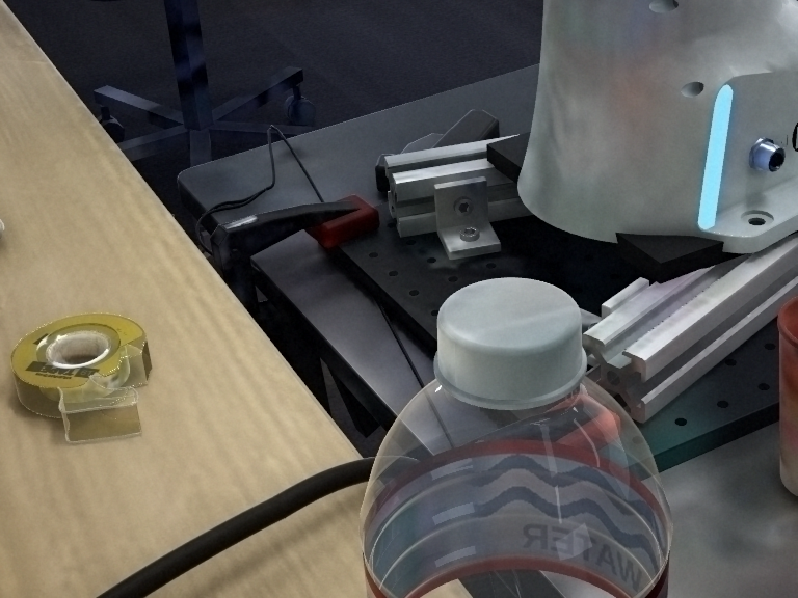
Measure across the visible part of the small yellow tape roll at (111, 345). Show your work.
Real size ≈ 5.5 cm
Edges: (15, 386), (151, 369)
Size in pixels = √((151 − 15)² + (386 − 369)²) = 137 px
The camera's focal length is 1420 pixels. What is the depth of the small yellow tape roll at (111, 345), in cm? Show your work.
Distance = focal length × real size ÷ size in pixels = 1420 × 5.5 ÷ 137 = 57.0 cm
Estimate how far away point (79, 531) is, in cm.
51.3
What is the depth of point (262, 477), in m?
0.533
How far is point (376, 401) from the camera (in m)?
0.749
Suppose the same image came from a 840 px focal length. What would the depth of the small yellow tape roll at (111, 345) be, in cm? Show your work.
Distance = focal length × real size ÷ size in pixels = 840 × 5.5 ÷ 137 = 33.7 cm
